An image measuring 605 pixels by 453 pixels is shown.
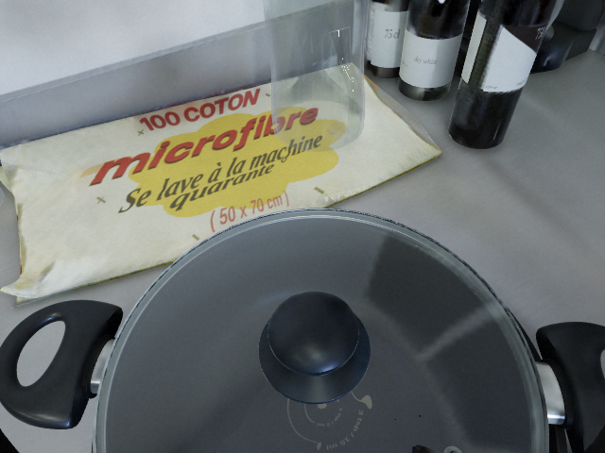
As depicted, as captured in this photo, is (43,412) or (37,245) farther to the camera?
(37,245)

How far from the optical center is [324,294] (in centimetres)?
21.7

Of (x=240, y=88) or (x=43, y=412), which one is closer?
(x=43, y=412)

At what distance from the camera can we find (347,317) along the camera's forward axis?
20.7 cm

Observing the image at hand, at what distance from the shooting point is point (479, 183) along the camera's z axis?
1.644ft

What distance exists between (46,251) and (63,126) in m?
0.185

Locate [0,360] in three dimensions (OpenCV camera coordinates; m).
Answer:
(-0.180, 0.080, 0.247)

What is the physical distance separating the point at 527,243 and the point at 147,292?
0.377m

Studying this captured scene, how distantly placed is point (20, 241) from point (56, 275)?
74 mm

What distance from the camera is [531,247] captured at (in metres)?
0.433

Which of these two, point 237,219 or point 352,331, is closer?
point 352,331

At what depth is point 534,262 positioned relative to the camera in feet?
1.379

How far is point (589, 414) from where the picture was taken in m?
0.221

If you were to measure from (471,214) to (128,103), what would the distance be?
46.9 centimetres

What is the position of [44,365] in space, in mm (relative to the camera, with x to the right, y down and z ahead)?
(-231, 125, 371)

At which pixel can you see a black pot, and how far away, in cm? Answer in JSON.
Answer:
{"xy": [73, 363], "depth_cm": 25.0}

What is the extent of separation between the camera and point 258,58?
2.054 ft

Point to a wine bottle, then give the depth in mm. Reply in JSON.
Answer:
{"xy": [495, 35], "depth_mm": 439}

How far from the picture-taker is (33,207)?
498mm
